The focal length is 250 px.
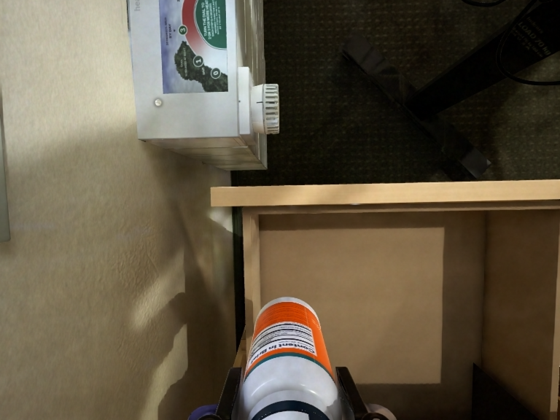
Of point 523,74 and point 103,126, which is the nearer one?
point 103,126

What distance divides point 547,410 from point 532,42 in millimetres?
533

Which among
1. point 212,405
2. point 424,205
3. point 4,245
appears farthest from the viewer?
point 424,205

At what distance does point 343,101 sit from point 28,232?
2.900 ft

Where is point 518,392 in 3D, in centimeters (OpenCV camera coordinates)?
(28.9, 22.1, 30.4)

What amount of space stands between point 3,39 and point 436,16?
1.11 meters

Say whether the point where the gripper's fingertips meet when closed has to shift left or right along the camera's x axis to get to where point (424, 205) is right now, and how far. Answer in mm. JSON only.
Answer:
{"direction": "right", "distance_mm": 142}

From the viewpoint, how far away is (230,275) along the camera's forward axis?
744 millimetres

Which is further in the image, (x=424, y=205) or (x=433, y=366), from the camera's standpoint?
(x=433, y=366)

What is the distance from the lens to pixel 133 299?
0.28m

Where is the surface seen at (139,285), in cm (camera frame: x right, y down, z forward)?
(-16.3, 8.8, 29.1)

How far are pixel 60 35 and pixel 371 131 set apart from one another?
839 millimetres

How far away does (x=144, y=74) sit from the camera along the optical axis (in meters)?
0.29

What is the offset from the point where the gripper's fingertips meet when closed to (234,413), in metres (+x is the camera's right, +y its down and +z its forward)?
(-0.024, -0.009, -0.035)

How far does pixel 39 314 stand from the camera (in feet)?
0.57

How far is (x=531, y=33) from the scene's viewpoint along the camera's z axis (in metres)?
0.41

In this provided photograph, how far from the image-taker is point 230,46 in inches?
11.11

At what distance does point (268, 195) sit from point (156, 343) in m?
0.26

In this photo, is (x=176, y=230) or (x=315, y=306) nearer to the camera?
(x=315, y=306)

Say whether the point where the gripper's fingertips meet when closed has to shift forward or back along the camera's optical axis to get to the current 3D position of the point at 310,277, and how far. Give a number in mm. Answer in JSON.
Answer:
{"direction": "forward", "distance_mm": 209}

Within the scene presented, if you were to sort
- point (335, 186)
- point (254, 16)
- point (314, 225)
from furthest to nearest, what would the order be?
point (254, 16) > point (314, 225) > point (335, 186)

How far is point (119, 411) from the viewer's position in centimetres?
25.4

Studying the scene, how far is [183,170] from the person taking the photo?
420 millimetres

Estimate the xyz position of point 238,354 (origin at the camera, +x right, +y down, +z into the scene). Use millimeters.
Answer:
(-63, 219, 380)

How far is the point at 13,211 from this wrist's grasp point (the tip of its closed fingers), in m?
0.20

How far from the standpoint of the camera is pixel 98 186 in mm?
231

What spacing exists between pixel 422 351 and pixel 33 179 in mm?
473
